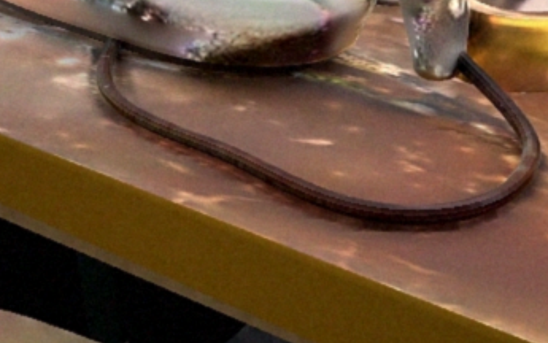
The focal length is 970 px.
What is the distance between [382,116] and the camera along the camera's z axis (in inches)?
17.49

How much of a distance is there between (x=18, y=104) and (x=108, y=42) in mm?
66

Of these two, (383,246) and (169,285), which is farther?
(169,285)

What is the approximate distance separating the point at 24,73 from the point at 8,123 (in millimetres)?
53

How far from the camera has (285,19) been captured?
0.456m

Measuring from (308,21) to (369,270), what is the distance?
157 mm

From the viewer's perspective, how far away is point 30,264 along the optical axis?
1.080 m

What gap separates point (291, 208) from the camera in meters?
0.378

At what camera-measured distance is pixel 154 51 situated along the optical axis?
19.65 inches

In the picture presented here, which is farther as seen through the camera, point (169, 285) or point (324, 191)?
point (169, 285)

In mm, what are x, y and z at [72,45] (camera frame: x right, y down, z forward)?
(-106, -67, 523)

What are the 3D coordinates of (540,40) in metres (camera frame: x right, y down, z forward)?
(0.126, -0.062, 0.453)

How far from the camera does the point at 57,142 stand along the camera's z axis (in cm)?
43.0

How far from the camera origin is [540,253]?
34.8 cm

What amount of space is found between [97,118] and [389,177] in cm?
14.0

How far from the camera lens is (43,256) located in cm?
109.3

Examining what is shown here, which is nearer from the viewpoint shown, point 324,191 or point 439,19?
point 324,191

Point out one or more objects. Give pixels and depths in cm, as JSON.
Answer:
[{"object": "dark brown cord", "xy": [475, 72], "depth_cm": 42.9}]
